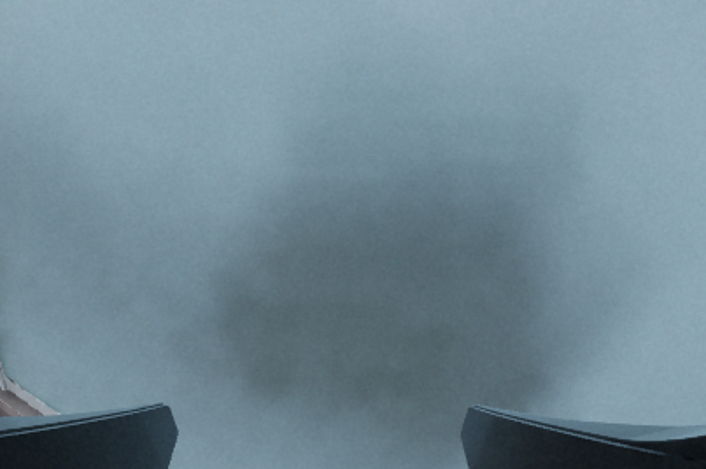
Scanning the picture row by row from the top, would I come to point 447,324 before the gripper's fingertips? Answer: Yes.
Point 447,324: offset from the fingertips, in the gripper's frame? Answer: Right 48 mm / down 16 mm / forward 61 mm.
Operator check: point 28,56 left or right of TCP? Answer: Left.
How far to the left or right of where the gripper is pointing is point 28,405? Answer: Left 253 mm.
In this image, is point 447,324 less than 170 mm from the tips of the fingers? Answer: Yes.
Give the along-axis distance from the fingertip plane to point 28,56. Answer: 105 mm.
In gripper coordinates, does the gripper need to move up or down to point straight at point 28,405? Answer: Down.
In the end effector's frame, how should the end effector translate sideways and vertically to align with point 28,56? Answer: Left 132 mm / up 92 mm.
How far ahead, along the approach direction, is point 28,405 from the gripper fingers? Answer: 131 mm.
